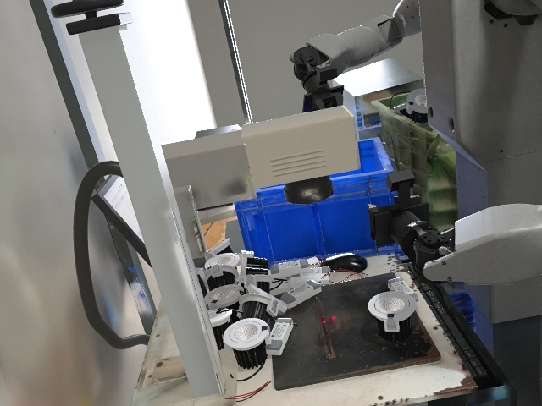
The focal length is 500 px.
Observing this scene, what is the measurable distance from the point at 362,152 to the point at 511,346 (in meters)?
0.631

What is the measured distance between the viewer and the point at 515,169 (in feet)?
3.364

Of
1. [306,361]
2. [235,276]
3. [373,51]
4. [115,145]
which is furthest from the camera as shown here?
[373,51]

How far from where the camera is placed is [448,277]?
0.766 metres

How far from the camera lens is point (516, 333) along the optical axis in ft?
3.999

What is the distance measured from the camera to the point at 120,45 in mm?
662

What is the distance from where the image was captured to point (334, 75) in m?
1.151

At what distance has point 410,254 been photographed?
2.820ft

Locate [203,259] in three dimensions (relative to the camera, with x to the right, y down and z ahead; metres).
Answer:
(-0.185, 0.155, 1.373)

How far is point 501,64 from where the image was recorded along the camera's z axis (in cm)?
94.5

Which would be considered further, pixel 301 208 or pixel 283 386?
pixel 301 208

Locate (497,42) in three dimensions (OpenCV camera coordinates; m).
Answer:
(0.422, -0.299, 0.929)

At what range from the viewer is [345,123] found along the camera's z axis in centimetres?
81.3

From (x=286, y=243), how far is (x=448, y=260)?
56.9cm

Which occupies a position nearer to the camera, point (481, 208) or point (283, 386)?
point (283, 386)

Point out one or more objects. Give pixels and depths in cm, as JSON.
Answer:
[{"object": "black mouse", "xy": [339, 261], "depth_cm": 120.5}, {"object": "grey column", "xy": [109, 74], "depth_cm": 67.5}]

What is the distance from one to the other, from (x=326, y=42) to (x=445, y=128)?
1.424 ft

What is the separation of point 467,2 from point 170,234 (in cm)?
66.6
